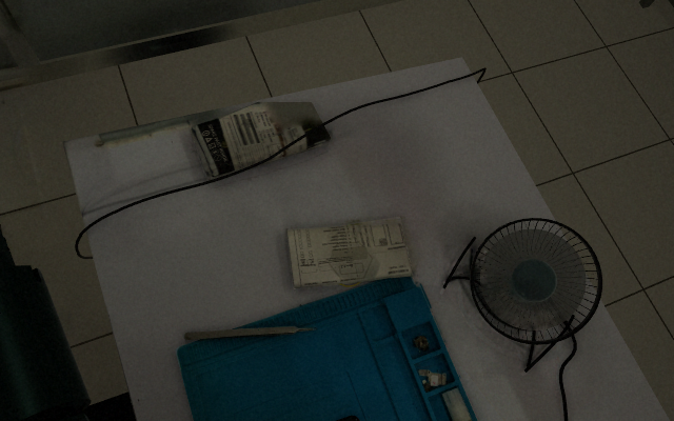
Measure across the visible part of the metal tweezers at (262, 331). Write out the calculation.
Real span ≈ 15.4 cm
Opposite edges: (184, 336), (315, 329)
Span in pixels = √((315 - 184)² + (336 - 329)²) = 131 px
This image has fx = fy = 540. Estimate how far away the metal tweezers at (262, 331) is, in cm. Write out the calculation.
Distance = focal length · real span / span in pixels = 540 · 15.4 / 131 = 63.5 cm
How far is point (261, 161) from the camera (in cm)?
68.8
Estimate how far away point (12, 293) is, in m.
0.306
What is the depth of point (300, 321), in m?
0.659
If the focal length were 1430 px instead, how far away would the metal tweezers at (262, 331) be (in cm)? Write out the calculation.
Distance = focal length · real span / span in pixels = 1430 · 15.4 / 131 = 168.1 cm
